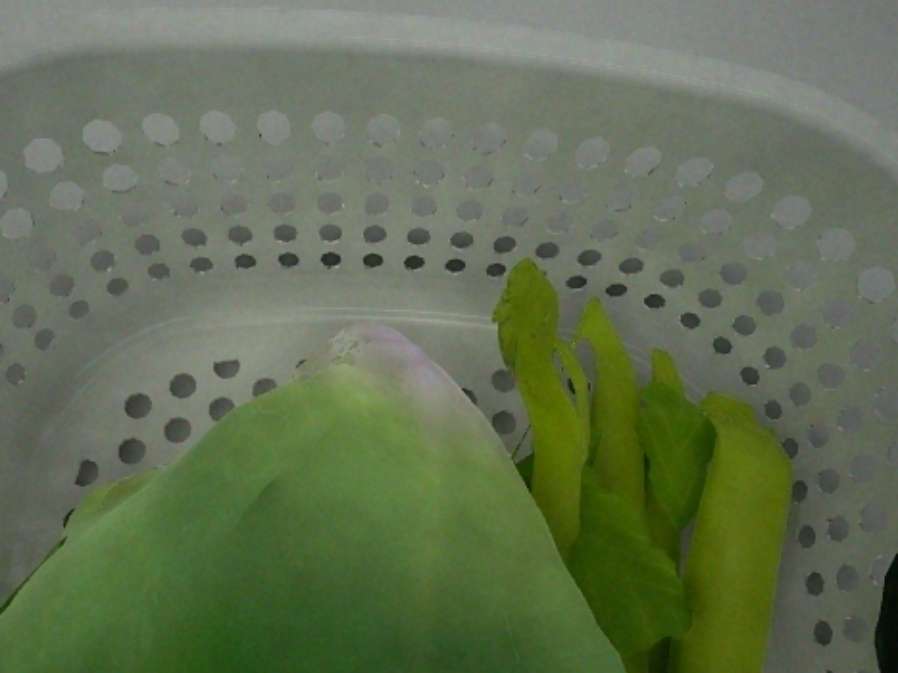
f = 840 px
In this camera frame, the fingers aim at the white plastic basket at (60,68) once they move up.
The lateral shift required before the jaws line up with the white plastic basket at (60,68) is 70 mm left.
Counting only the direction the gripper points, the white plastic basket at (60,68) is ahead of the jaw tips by 98 mm.
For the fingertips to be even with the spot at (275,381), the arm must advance 144 mm.
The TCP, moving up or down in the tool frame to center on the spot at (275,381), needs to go 37 mm down.
